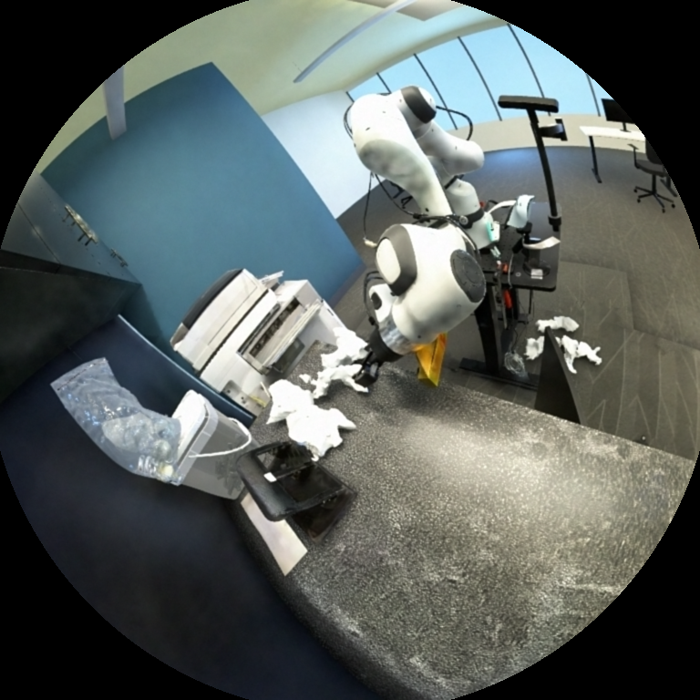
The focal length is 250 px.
The distance from the camera to the clear plastic bag at (141,448) is three hundred ninety millimetres.
From the lens, the white crumpled paper at (326,378) is about six hundred thirty-two millimetres away.
Between the spot at (468,555) and the spot at (582,334), the more distant from the lens is the spot at (582,334).
The estimated depth of the spot at (287,313) from the camera is one thousand two hundred twenty millimetres.
In camera coordinates, the spot at (268,346) has a depth of one thousand one hundred twenty-four millimetres.
In this image, the depth of the spot at (445,334) is roughly four hundred sixty-eight millimetres.
The range from the camera to the spot at (344,482) is four hundred ninety-three millimetres.
